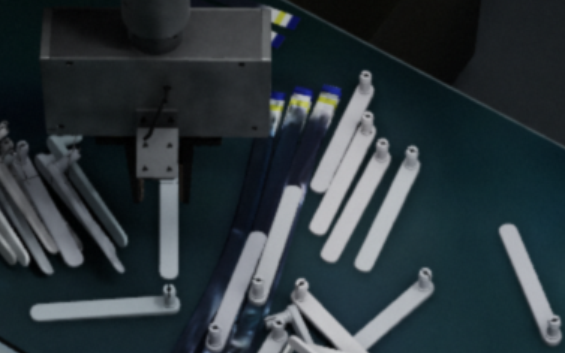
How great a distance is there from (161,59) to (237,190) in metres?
0.244

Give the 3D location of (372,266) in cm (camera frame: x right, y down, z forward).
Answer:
(6.4, 6.5, 170.9)

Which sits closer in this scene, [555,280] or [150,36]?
[150,36]

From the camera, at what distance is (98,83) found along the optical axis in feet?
5.067

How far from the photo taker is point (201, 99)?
1.559 meters

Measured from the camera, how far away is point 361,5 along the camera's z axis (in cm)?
233.1

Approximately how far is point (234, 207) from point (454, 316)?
0.181m

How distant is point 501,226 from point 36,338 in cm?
34.4

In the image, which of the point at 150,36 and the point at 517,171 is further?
the point at 517,171

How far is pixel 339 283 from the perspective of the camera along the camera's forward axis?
170.5 centimetres

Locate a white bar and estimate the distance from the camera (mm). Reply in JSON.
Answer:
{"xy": [171, 190], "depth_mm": 1742}

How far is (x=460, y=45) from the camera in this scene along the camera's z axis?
2628 millimetres

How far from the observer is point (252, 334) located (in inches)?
65.86

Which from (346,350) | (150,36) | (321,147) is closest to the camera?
(150,36)

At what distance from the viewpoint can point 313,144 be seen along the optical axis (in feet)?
5.805

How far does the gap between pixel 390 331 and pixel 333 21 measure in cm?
68.8

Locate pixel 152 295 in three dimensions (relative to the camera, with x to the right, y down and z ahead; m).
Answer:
(-0.092, 0.084, 1.697)

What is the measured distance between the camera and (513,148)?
5.823 feet
